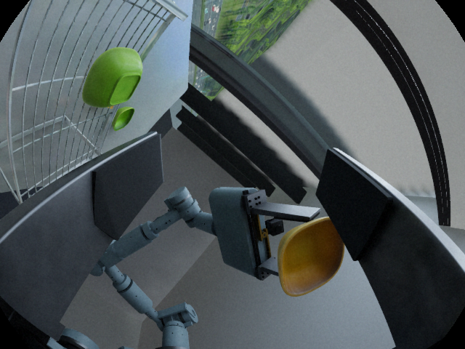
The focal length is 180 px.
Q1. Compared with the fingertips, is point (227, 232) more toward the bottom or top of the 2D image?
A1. bottom

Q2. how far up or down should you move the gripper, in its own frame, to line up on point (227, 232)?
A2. down 17.5 cm

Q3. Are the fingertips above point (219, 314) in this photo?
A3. yes

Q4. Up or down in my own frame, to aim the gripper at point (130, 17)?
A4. up

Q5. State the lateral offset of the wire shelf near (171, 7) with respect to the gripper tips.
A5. left 8.7 cm

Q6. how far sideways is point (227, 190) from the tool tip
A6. left 2.4 cm

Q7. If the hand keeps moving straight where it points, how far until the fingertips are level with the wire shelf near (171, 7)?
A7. approximately 12.7 cm

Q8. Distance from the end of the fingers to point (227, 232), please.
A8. approximately 22.6 cm

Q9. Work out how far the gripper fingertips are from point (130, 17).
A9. approximately 43.3 cm

